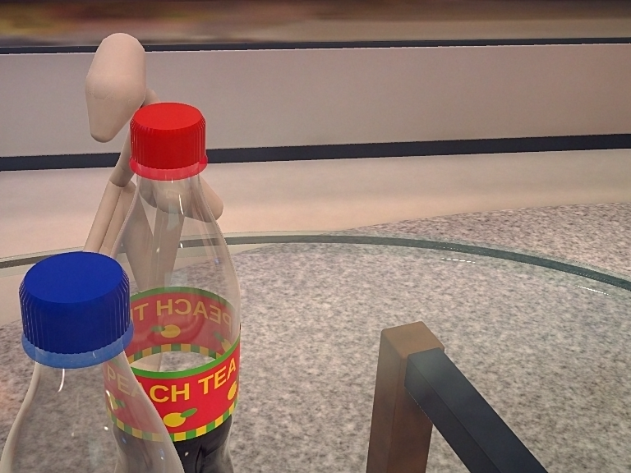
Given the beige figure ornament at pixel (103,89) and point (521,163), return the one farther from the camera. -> point (521,163)
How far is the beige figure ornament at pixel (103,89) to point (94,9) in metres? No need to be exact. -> 1.4 m
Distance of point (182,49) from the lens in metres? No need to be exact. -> 1.6 m
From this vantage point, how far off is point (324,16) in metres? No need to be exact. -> 1.8 m
